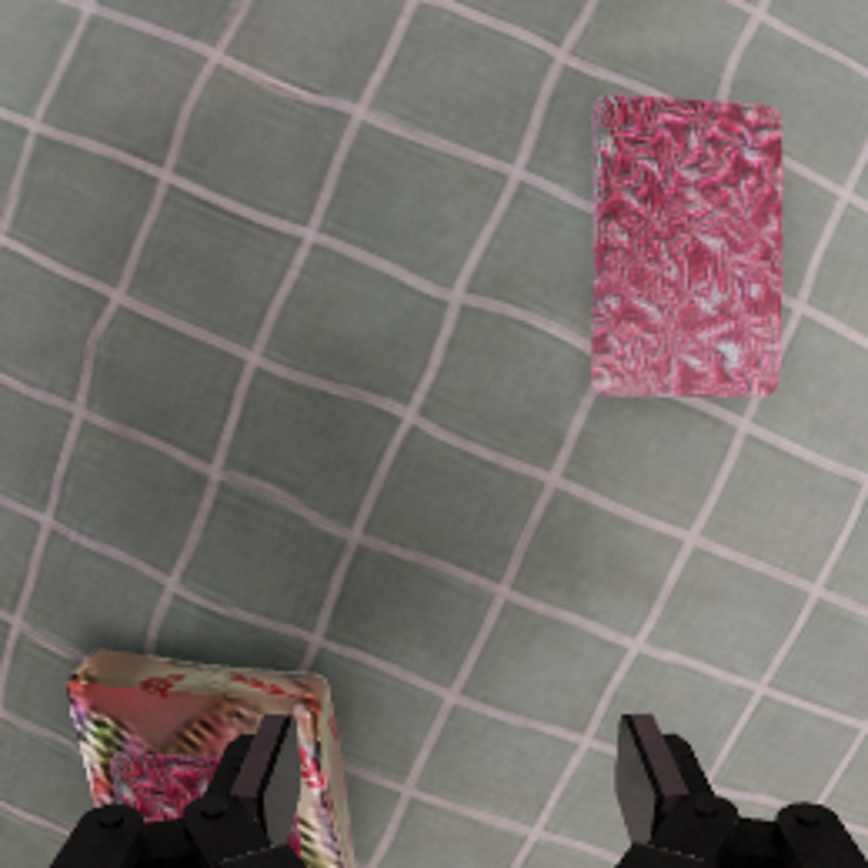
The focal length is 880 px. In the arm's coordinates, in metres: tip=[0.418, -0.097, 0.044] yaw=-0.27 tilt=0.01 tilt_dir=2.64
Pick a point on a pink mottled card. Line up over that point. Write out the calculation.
Pink mottled card: pixel (652, 245)
Going straight down, the gripper lands at: (458, 630)
Error right in the picture ~ 0.055 m
Error up in the picture ~ 0.116 m
Picture right, in the arm's axes = (cos(yaw), sin(yaw)) = (cos(-0.27), sin(-0.27)) = (0.964, -0.267)
Picture up, in the arm's axes = (-sin(yaw), cos(yaw)) = (0.267, 0.964)
Move = error right * picture right + error up * picture up = 0.055 * (0.964, -0.267) + 0.116 * (0.267, 0.964) = (0.084, 0.097) m
Target = tip + move = (0.418, -0.097) + (0.084, 0.097) = (0.502, 0.000) m
Length of the move = sqrt(0.084**2 + 0.097**2) = 0.128 m
Lined up to begin with (within 0.02 m)? 0.128 >= 0.02, so no
